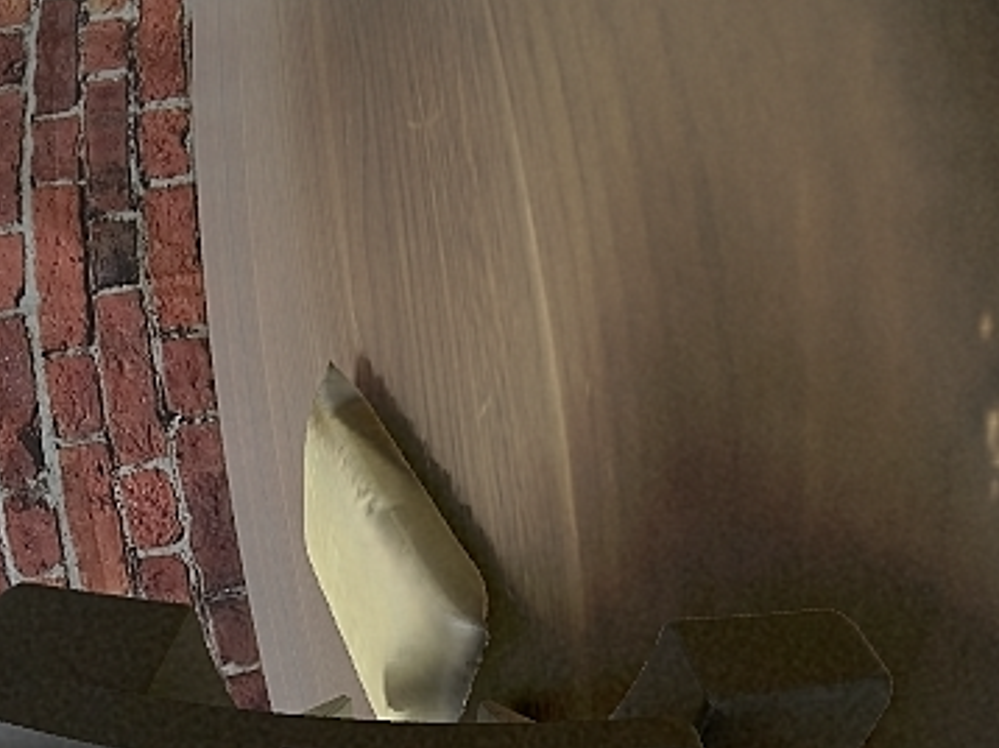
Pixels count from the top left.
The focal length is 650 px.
Counting only the direction the gripper points, the spot at pixel (542, 135) is ahead of the jaw tips by 0.8 cm.
The left/right gap between the gripper fingers and the spot at pixel (383, 286) measures 1.0 cm left.
The lateral offset of the spot at pixel (542, 135) from the gripper fingertips is 2.3 cm right.
Measured from the camera, the spot at pixel (383, 286) is 18.2 cm away.
